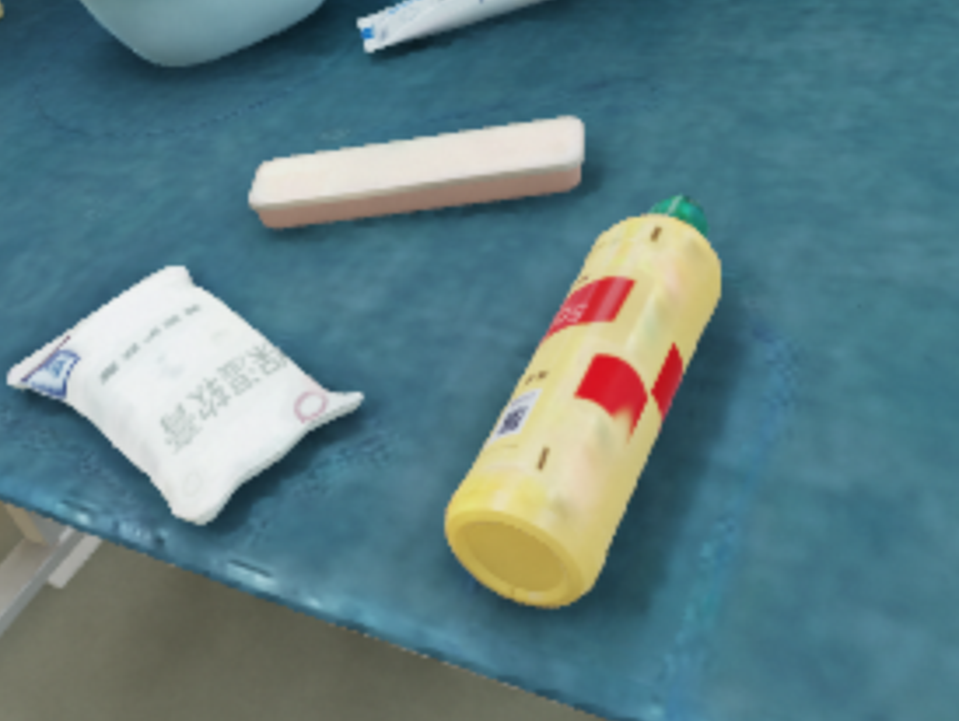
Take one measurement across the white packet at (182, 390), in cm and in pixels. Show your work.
Physical size ≈ 9.8 cm
Opposite edges: (129, 458), (239, 318)
Apparent size = sqrt((239 - 129)^2 + (458 - 318)^2) = 178 px
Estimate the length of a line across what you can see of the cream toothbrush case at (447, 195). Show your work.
Physical size ≈ 19.6 cm
Opposite edges: (263, 222), (580, 177)
Apparent size = sqrt((580 - 263)^2 + (222 - 177)^2) = 320 px
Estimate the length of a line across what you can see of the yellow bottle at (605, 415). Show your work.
Physical size ≈ 6.0 cm
Opposite edges: (523, 374), (653, 439)
Apparent size = sqrt((653 - 523)^2 + (439 - 374)^2) = 145 px
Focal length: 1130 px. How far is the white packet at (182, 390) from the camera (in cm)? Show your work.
Depth = focal length * physical size / apparent size = 1130 * 9.8 / 178 = 62.2 cm
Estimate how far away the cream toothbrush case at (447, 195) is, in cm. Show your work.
Depth = focal length * physical size / apparent size = 1130 * 19.6 / 320 = 69.2 cm
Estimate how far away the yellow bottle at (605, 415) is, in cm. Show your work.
Depth = focal length * physical size / apparent size = 1130 * 6.0 / 145 = 46.8 cm
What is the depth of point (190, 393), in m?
0.578
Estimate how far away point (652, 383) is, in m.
0.478
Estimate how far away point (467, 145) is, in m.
0.688
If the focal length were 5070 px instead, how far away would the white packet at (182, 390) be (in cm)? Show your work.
Depth = focal length * physical size / apparent size = 5070 * 9.8 / 178 = 279.1 cm
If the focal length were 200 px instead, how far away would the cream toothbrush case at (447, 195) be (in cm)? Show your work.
Depth = focal length * physical size / apparent size = 200 * 19.6 / 320 = 12.3 cm
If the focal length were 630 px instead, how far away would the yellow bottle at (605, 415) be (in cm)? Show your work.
Depth = focal length * physical size / apparent size = 630 * 6.0 / 145 = 26.1 cm
